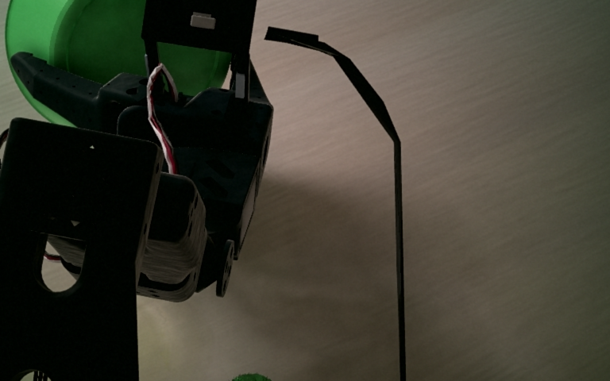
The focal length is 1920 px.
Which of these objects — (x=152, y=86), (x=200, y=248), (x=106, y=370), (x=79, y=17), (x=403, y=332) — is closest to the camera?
(x=106, y=370)

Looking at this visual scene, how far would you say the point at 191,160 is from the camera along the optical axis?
2.707 feet

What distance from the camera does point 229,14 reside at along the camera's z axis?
834 millimetres

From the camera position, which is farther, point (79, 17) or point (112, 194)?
point (79, 17)

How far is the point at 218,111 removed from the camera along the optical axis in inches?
33.16

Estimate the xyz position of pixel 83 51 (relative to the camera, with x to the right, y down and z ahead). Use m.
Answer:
(-0.103, -0.065, 0.889)

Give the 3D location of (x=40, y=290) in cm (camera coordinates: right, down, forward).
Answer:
(-8.6, 3.3, 62.1)

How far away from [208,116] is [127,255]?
0.224 meters

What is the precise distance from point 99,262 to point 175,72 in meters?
0.300

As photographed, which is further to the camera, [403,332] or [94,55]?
[94,55]

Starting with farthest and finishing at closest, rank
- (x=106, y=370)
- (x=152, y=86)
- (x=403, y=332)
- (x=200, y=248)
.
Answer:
(x=152, y=86) → (x=403, y=332) → (x=200, y=248) → (x=106, y=370)

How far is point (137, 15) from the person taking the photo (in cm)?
89.2

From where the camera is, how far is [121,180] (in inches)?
24.49

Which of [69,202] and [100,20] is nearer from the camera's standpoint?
[69,202]

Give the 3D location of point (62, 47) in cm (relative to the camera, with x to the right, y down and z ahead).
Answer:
(-11.2, -6.6, 88.3)

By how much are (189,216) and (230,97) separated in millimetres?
203

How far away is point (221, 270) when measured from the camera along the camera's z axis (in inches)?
30.73

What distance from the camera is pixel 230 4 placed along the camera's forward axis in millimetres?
834

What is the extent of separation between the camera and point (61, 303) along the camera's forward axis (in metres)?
0.619

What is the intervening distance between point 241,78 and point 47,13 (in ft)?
0.355

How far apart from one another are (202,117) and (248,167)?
3.2 cm

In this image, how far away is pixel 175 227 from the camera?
650 millimetres
